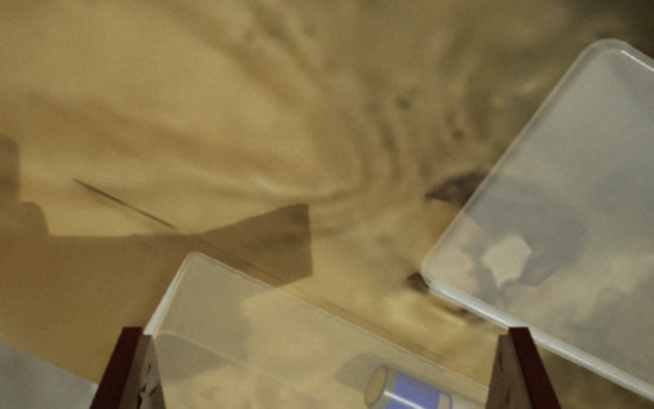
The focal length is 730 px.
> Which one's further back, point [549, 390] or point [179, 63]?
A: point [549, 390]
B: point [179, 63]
B
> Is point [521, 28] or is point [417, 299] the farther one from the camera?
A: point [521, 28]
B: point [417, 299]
B
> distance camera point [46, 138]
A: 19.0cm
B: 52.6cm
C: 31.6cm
A
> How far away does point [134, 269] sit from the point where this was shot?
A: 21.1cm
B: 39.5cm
A
